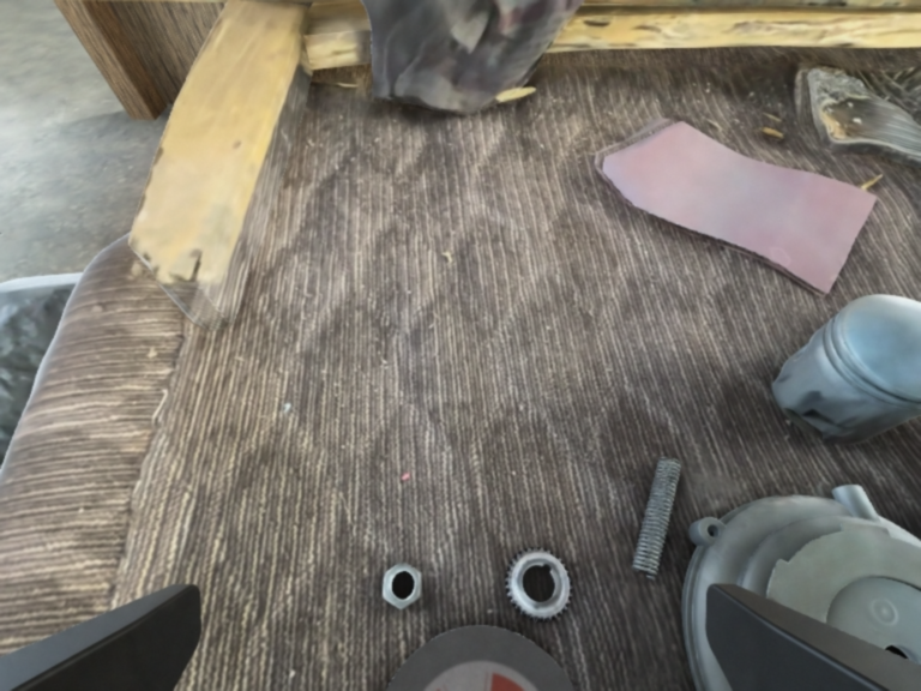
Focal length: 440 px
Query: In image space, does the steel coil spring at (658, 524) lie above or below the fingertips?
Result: Above
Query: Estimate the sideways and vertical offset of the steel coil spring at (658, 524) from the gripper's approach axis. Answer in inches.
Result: Right 4.2 inches, down 2.2 inches
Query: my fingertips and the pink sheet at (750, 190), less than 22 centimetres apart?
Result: No
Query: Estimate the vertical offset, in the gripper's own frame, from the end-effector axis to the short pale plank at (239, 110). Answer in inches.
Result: Up 8.1 inches
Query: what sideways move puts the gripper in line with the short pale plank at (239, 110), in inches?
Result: Left 6.2 inches
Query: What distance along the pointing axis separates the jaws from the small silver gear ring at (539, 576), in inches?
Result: Approximately 5.9 inches
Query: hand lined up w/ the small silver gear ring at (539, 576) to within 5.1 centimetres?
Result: No
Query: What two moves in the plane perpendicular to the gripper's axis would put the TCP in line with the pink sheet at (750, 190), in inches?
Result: Right 9.0 inches, up 6.2 inches
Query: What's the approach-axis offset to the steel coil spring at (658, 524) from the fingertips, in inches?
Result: Approximately 6.1 inches
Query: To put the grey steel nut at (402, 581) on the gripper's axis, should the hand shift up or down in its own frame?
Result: Down
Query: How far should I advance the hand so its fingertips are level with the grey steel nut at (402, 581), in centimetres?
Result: Approximately 15.1 centimetres
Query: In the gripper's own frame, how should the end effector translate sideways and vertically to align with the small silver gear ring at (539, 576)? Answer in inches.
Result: Right 1.7 inches, down 3.1 inches
